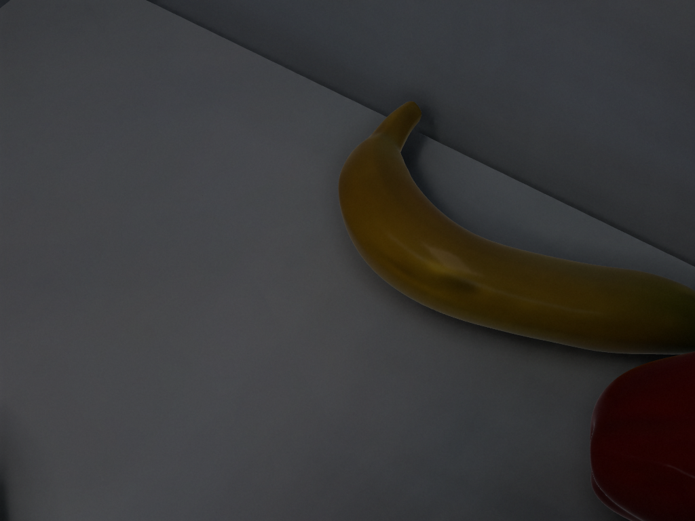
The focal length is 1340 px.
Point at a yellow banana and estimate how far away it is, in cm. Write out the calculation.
Location: (380, 188)
Edge pixels: (348, 157), (641, 354)
Size in pixels = sqrt((641 - 348)^2 + (354 - 157)^2) = 353 px
True size: about 15.1 cm
Distance = focal length * true size / size in pixels = 1340 * 15.1 / 353 = 57.3 cm
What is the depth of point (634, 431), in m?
0.477
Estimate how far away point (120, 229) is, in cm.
61.7
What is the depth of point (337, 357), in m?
0.567
